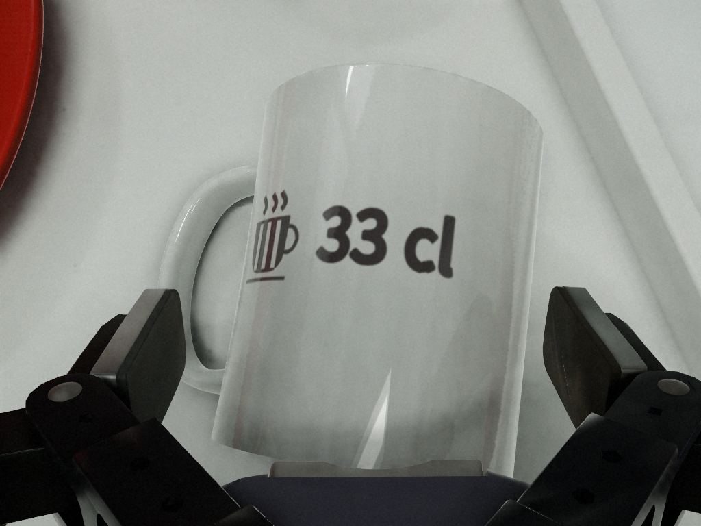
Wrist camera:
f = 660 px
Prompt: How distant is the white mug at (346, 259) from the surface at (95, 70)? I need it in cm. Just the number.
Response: 15

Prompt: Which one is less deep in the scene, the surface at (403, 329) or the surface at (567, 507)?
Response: surface at (567, 507)

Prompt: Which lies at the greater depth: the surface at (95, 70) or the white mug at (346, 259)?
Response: surface at (95, 70)

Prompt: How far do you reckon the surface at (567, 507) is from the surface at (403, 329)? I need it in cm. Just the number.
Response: 7

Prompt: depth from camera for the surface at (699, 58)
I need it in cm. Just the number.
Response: 25

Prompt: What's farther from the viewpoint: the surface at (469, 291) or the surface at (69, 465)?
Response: surface at (469, 291)

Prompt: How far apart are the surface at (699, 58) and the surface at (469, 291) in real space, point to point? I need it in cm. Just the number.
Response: 17

